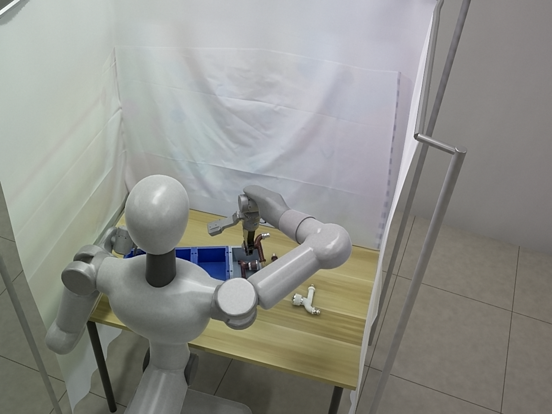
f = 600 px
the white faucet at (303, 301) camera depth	2.08 metres
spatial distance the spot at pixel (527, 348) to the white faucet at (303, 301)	1.44 metres
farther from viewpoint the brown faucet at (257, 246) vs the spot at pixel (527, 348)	The spot at pixel (527, 348)
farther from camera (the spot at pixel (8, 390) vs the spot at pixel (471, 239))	The spot at pixel (471, 239)
